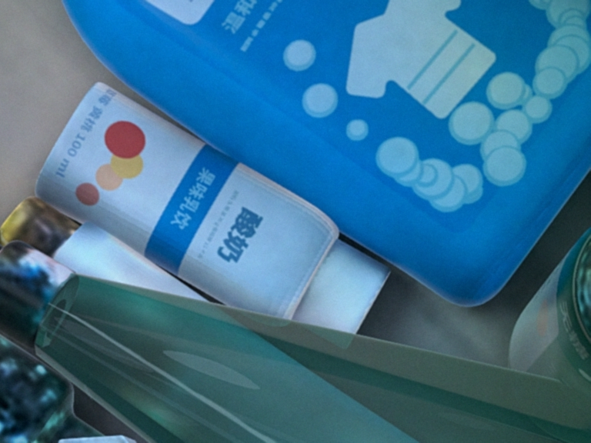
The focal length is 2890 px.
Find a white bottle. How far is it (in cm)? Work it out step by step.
Position in the image: (108, 174)
Edges: (60, 135), (311, 280)
Apparent size = sqrt((311 - 60)^2 + (280 - 135)^2) = 290 px
True size: about 10.4 cm
Depth = focal length * true size / apparent size = 2890 * 10.4 / 290 = 103.6 cm
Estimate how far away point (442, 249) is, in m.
1.025
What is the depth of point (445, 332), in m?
1.073
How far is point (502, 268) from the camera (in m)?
1.024
